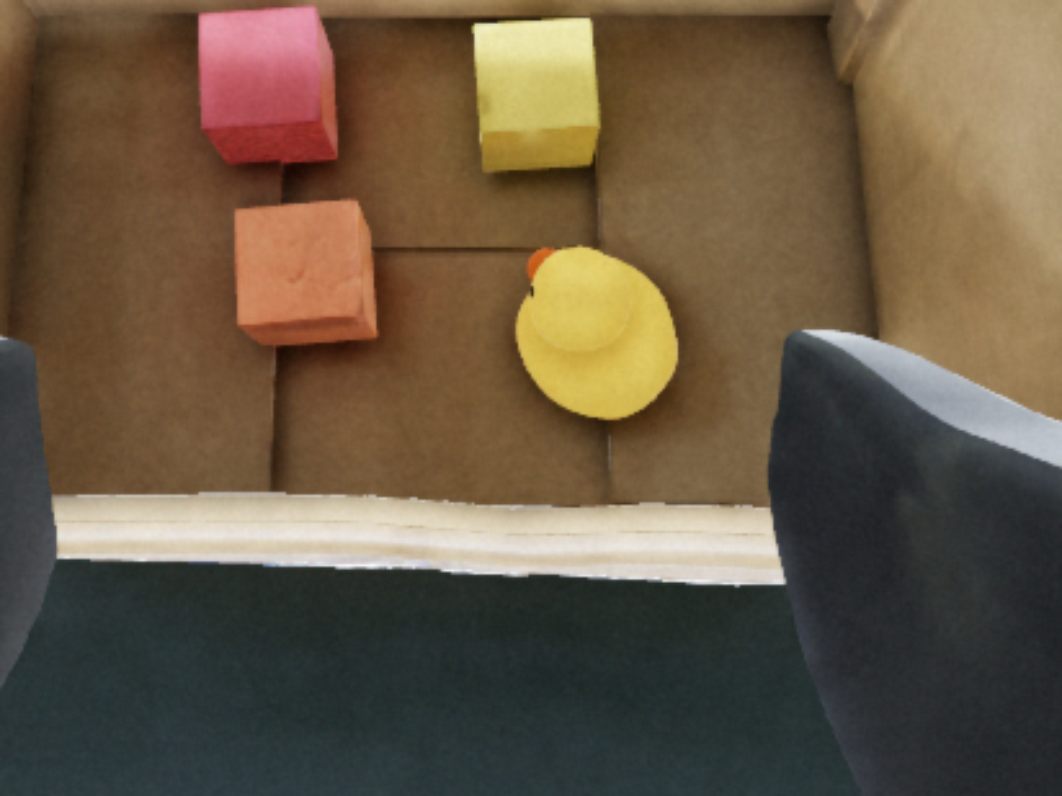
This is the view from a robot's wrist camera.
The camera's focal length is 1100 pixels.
Set the gripper width for the yellow rubber duck: how wide is it?
[A] 47 millimetres [B] 23 millimetres [C] 96 millimetres
A
In the real world, how wide is the yellow cube block at (555,78)?
[A] 132 millimetres [B] 257 millimetres [C] 35 millimetres [D] 68 millimetres
C
What does the pink cube block at (253,83) measure across?
[A] 84 millimetres [B] 42 millimetres
B
For the orange cube block at (292,282), is its width over 25 millimetres?
[A] Yes [B] No
A
